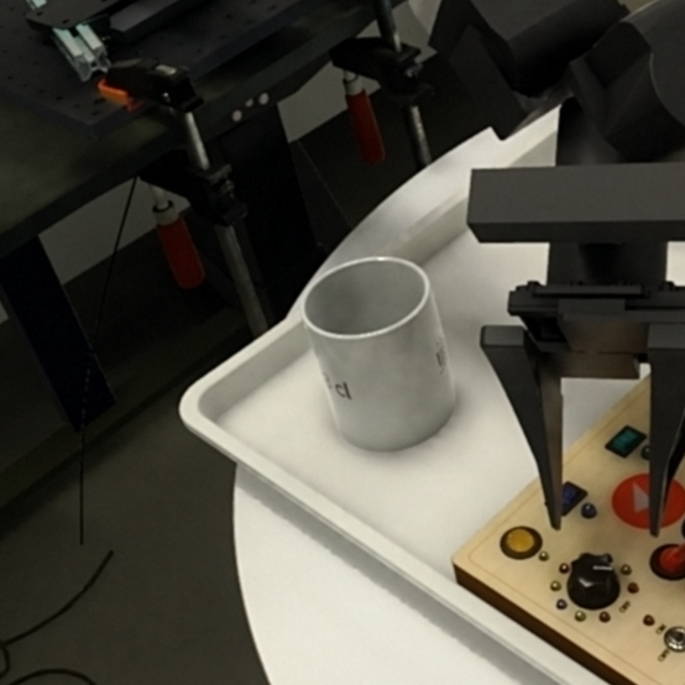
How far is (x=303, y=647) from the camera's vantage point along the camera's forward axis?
686 mm

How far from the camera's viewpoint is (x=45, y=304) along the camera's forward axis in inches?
70.74

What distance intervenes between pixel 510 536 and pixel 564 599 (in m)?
0.048

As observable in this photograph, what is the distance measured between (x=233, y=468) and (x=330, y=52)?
0.973 m

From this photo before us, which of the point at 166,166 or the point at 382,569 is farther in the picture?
the point at 166,166

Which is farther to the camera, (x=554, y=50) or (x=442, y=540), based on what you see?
(x=442, y=540)

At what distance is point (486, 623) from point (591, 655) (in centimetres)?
5.8

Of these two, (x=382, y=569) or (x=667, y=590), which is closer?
(x=667, y=590)

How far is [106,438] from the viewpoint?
193.9 centimetres

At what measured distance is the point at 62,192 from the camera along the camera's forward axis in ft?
2.757

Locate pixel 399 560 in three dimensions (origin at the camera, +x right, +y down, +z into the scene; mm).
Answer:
(32, 121, 678)

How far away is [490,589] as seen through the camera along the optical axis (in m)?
0.646

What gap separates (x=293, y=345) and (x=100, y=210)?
5.257 feet

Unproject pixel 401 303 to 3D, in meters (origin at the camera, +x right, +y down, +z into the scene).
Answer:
(0.038, -0.025, 0.797)

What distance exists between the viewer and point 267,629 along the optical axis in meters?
0.700

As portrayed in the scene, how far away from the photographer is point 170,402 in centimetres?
204.7

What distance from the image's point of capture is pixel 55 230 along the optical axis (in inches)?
92.11

